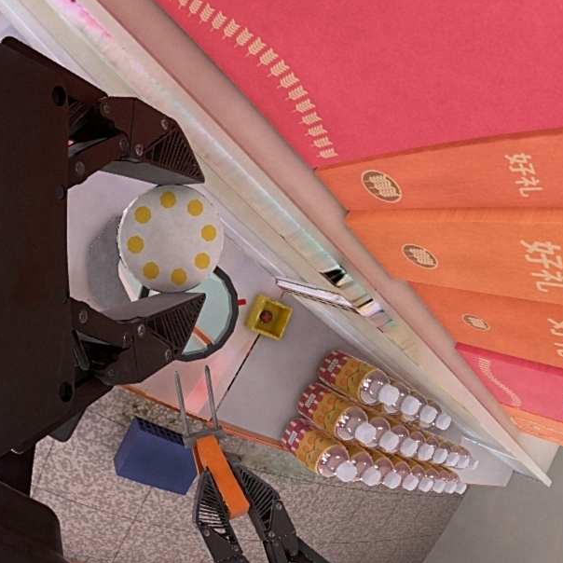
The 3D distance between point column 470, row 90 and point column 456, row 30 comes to 4.6 centimetres.
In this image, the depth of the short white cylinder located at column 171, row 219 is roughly 18.6 centimetres.
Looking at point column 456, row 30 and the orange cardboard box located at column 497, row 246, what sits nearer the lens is point column 456, row 30.
